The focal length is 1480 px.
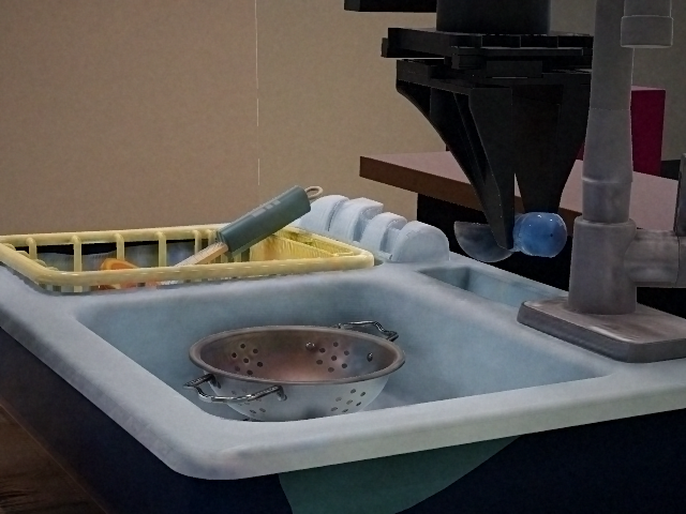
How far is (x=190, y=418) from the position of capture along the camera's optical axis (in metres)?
0.527

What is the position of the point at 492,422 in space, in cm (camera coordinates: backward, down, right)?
(-54.1, 6.1, 5.5)

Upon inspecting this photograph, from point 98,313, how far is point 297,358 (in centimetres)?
10.1

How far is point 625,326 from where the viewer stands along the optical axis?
25.30 inches

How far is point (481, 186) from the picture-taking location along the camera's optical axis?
728mm

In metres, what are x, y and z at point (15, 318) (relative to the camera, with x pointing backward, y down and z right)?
(-0.665, 0.028, -0.147)

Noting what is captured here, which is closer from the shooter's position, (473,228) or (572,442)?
(572,442)

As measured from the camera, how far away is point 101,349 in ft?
2.013

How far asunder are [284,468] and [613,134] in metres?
0.242

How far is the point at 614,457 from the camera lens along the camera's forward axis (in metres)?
0.601

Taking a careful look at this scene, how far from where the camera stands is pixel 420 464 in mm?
554

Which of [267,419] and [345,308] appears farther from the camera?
[345,308]

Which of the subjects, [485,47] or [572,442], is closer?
[572,442]

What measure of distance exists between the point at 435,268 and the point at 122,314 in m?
0.176

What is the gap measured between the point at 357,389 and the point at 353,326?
9.5 centimetres

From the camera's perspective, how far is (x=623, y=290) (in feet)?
2.172

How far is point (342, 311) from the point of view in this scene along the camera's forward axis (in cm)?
76.7
